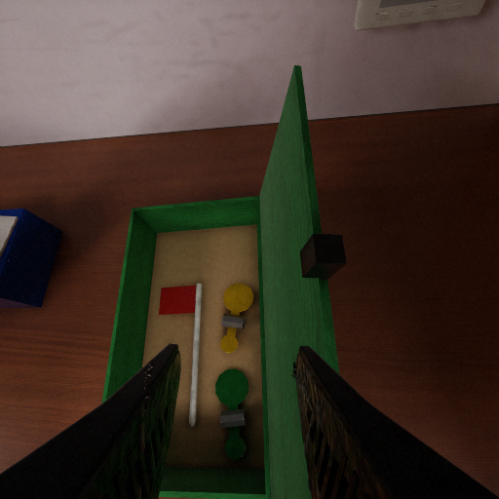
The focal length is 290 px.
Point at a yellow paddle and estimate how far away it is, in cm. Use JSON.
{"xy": [240, 292], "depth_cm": 43.6}
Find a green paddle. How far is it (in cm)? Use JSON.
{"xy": [231, 394], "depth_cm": 38.4}
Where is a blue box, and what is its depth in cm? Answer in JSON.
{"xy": [36, 247], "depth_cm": 48.1}
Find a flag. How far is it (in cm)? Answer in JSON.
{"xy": [189, 298], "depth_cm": 44.5}
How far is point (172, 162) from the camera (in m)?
0.563
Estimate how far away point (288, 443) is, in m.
0.221
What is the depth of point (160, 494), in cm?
29.5
